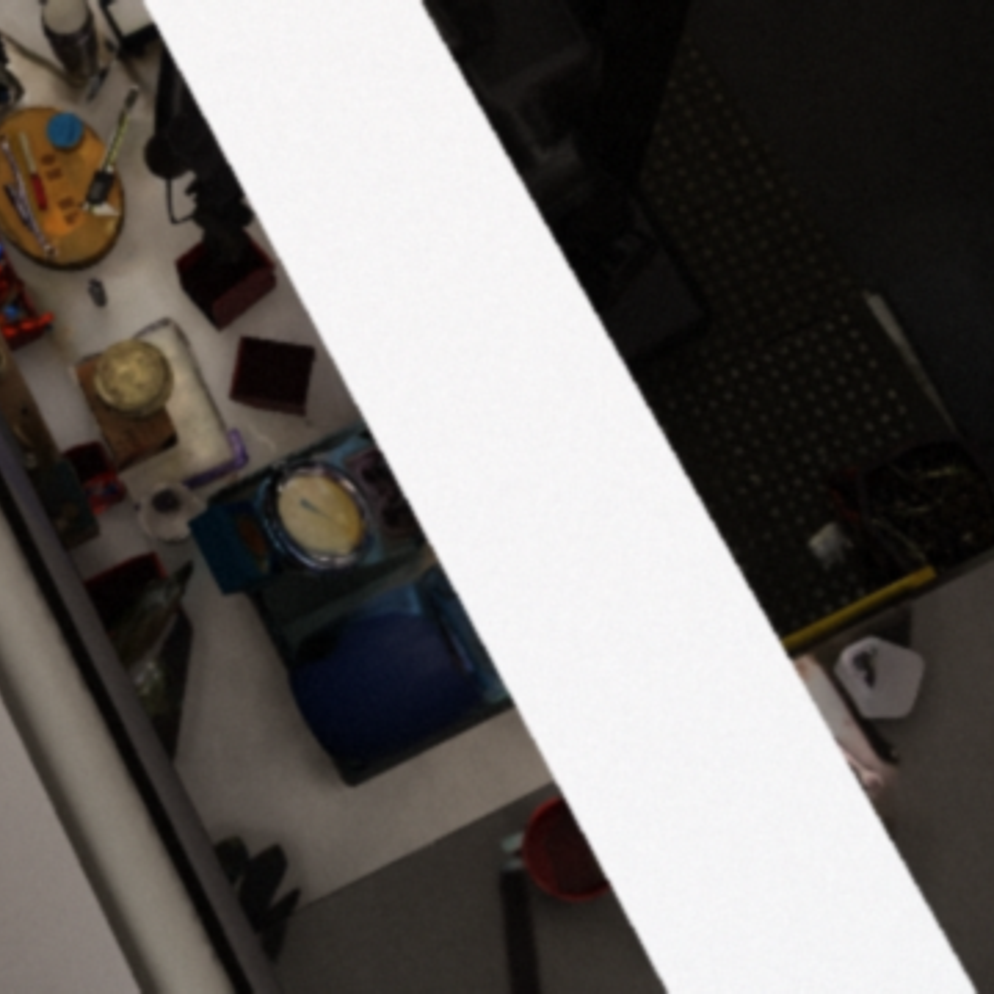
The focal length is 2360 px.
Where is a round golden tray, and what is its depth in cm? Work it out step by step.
Pixel: (64, 194)
Edge pixels: (16, 113), (91, 264)
Size in the image = √((91 - 16)² + (264 - 113)²) = 169 px
True size ≈ 29.6 cm
Distance = focal length · true size / size in the image = 2360 · 29.6 / 169 = 413.3 cm
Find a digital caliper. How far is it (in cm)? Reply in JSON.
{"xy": [100, 191], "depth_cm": 395.3}
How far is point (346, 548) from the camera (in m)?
3.641
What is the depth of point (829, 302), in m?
4.788
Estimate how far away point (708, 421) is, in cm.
475.3
